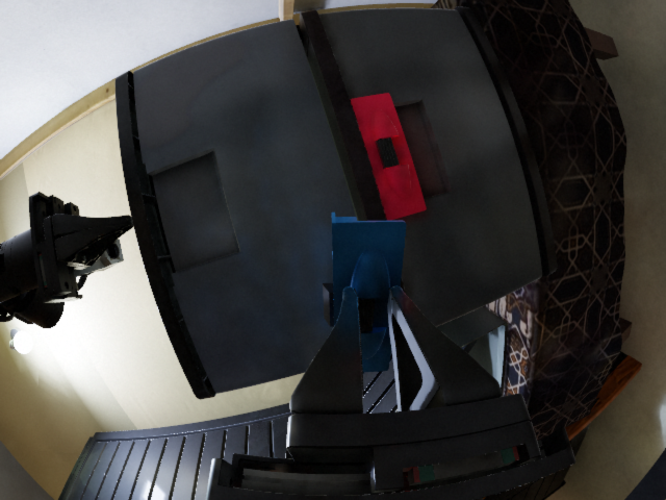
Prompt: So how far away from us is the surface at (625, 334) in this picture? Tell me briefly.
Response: Close to 42.3 centimeters.

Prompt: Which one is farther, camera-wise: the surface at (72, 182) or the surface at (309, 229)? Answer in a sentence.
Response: It would be the surface at (72, 182).

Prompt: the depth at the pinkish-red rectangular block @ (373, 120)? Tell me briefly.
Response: 21.2 centimeters or so.

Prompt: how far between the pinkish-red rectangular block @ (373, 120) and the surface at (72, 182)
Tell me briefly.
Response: Approximately 76.7 centimeters.

